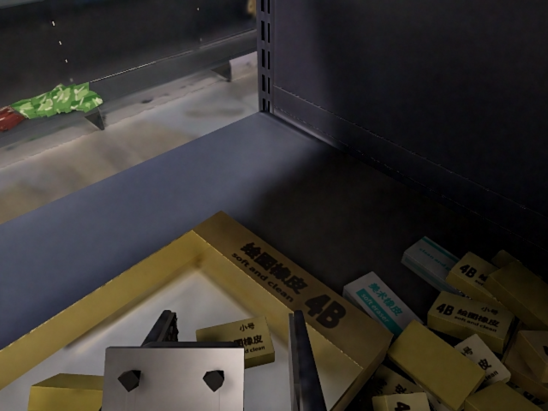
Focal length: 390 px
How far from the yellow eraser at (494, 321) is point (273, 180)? Roughly 18.1 centimeters in a straight line.
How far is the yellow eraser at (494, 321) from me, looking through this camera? The depth is 19.8 centimeters.
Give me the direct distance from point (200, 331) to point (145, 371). 13.0 centimeters or so.
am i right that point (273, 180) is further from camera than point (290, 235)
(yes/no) yes
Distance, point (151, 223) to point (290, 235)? About 9.9 centimeters, straight-line.
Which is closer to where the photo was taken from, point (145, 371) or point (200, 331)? Point (145, 371) is in front.
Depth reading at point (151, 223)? Its depth is about 27.9 centimeters.
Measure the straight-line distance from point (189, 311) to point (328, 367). Approximately 8.2 centimeters.
